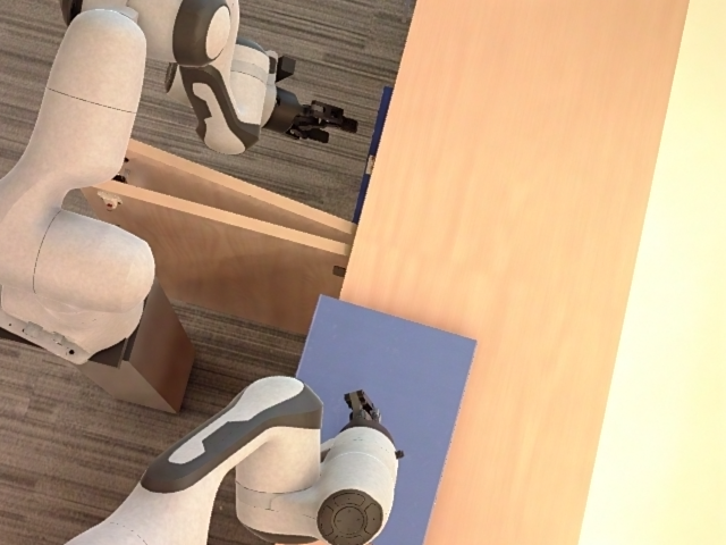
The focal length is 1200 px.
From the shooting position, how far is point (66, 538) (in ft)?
8.278

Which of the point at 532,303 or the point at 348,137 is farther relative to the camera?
the point at 348,137

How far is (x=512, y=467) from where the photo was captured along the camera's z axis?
1.719 m

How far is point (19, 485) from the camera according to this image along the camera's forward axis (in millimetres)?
2541

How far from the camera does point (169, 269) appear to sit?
227.2 centimetres

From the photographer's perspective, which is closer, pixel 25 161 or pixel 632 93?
pixel 25 161

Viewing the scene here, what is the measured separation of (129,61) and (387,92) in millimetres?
868

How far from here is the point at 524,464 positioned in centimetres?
172.0

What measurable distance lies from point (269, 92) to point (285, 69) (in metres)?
0.052

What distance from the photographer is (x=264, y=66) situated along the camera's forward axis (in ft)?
6.193

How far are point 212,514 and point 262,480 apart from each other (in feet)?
4.198

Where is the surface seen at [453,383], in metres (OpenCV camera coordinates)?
(0.128, 0.157, 1.703)

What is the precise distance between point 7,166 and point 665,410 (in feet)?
5.133

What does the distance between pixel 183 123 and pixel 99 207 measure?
850mm

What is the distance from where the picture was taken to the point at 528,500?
5.610 feet

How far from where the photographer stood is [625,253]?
1.796 meters

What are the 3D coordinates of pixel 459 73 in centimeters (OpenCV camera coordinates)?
(14.9, -30.5, 184.3)

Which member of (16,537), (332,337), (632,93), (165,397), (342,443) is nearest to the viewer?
(342,443)

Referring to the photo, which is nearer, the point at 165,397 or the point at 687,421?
the point at 687,421

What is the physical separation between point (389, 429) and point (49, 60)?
1.481m

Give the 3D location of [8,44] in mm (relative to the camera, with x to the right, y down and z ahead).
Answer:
(-810, -520, 2749)

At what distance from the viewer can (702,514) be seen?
186.6 centimetres

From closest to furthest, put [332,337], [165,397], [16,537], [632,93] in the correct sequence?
[332,337] < [632,93] < [165,397] < [16,537]
